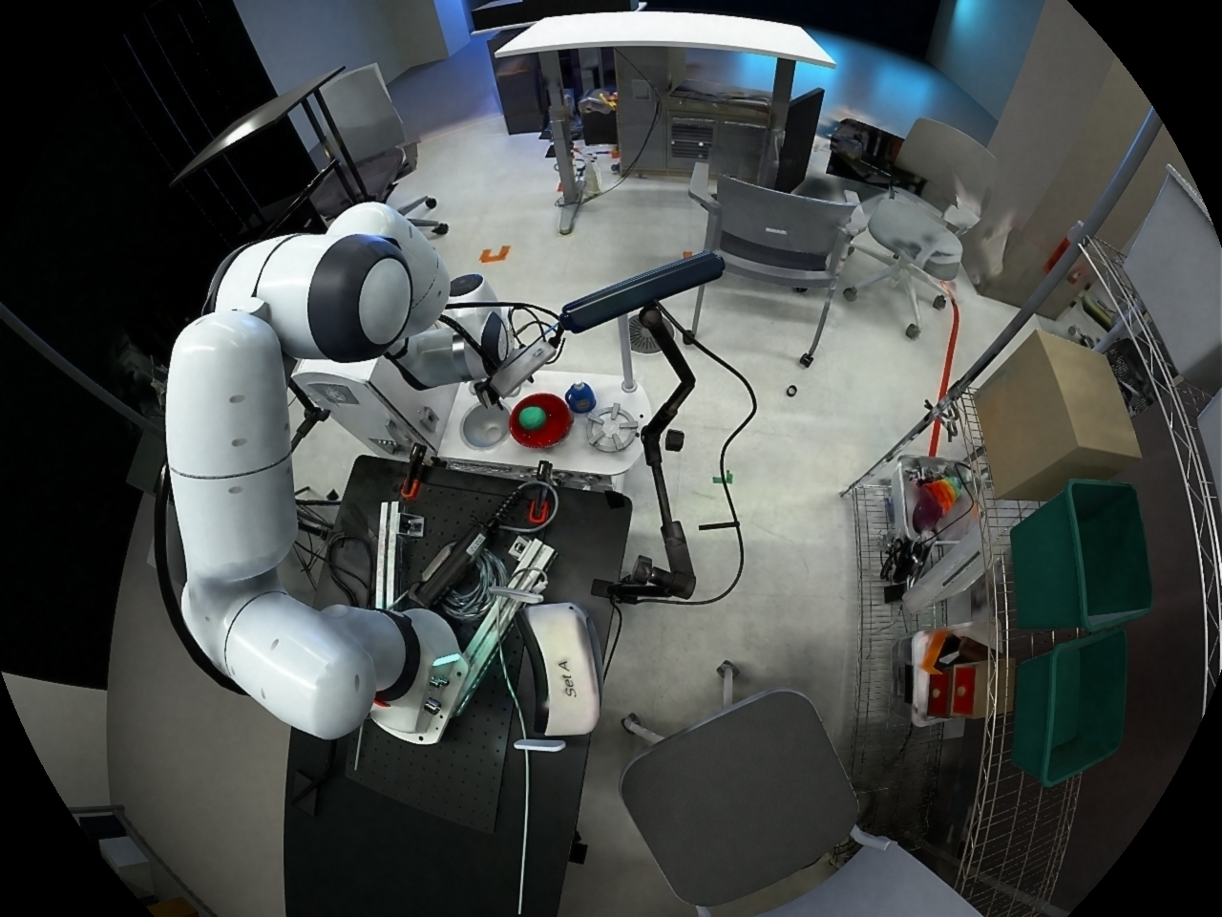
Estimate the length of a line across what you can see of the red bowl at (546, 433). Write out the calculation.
Actual size ≈ 15.8 cm
Edge pixels: (517, 442), (561, 398)
Apparent size = √((561 − 517)² + (442 − 398)²) = 62 px
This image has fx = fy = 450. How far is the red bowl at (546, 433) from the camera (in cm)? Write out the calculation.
Distance from the camera = focal length × actual size ÷ apparent size = 450 × 15.8 ÷ 62 = 114.7 cm
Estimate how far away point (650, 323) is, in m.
0.42
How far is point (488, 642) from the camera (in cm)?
64.0
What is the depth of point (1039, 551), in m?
0.54
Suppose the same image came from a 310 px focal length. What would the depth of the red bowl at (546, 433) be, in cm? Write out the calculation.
Distance from the camera = focal length × actual size ÷ apparent size = 310 × 15.8 ÷ 62 = 79.0 cm
